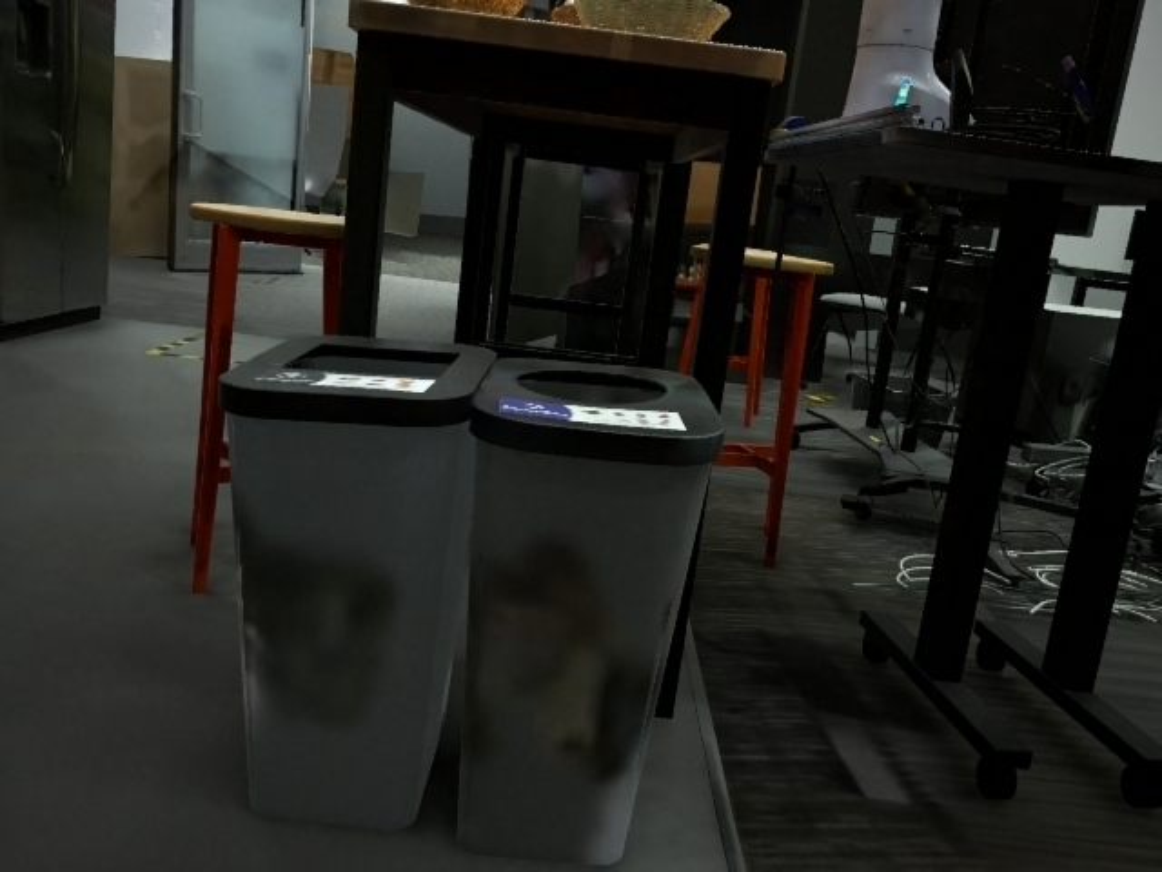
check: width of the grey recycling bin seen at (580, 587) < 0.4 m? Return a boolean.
True
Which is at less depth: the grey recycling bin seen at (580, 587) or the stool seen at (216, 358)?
The grey recycling bin.
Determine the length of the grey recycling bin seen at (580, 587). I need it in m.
Roughly 0.66 m.
